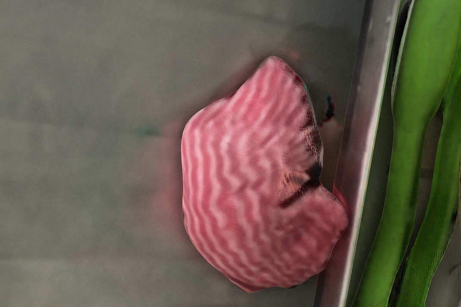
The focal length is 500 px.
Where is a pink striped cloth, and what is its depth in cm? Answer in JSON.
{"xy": [241, 186], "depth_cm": 21.9}
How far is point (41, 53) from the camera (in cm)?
21.0
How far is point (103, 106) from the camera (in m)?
0.225
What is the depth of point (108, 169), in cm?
23.2
